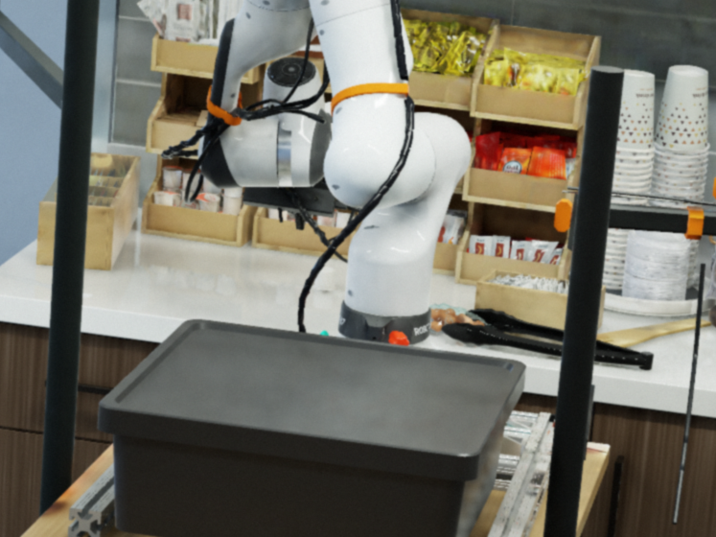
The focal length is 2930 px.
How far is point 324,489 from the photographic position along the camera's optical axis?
323.0 centimetres

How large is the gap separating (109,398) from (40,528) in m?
0.217

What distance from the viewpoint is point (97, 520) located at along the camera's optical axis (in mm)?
3390

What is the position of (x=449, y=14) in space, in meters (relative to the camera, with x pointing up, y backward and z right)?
(0.396, -4.570, 0.142)

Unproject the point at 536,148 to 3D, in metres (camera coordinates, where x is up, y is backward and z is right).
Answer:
(0.181, -4.412, 0.269)

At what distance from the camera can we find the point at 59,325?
11.579 feet

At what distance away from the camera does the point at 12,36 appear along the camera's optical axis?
12.415 ft

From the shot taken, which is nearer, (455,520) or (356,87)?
(455,520)

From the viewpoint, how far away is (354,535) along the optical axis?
3239mm

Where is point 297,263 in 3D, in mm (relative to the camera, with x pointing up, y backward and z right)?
(8, -4511, -93)

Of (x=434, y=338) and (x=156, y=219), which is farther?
(x=156, y=219)

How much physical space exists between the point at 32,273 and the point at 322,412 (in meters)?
1.121

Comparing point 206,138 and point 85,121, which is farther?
point 206,138

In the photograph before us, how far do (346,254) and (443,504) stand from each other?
1371 millimetres

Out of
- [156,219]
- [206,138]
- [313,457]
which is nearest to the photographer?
[313,457]

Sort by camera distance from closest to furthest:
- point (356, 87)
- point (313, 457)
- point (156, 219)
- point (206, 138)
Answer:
1. point (313, 457)
2. point (356, 87)
3. point (206, 138)
4. point (156, 219)

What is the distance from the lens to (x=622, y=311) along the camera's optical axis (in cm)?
437.9

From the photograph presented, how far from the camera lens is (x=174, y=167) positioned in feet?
15.284

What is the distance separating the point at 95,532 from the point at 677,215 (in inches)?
34.10

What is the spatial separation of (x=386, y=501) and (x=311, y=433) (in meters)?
0.112

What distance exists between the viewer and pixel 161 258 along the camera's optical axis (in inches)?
176.14

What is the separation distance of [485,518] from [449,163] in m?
0.485

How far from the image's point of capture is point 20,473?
427.9 centimetres
